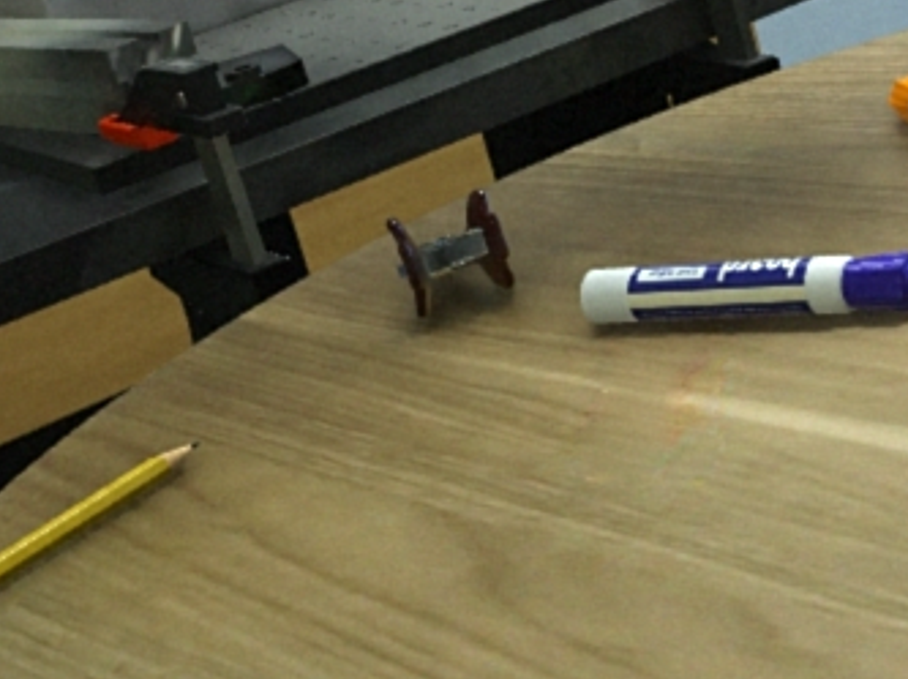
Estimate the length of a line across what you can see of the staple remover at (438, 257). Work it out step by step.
Real size ≈ 3.8 cm
Endpoints: (398, 271), (504, 235)
Size in pixels = √((504 - 398)² + (271 - 235)²) = 112 px
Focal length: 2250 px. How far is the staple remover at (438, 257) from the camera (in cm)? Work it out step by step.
Depth = focal length · real size / size in pixels = 2250 · 3.8 / 112 = 76.3 cm
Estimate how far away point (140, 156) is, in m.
0.950
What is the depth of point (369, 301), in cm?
82.0
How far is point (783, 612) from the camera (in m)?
0.520
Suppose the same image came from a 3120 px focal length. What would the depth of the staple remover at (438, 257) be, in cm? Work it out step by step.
Depth = focal length · real size / size in pixels = 3120 · 3.8 / 112 = 105.9 cm
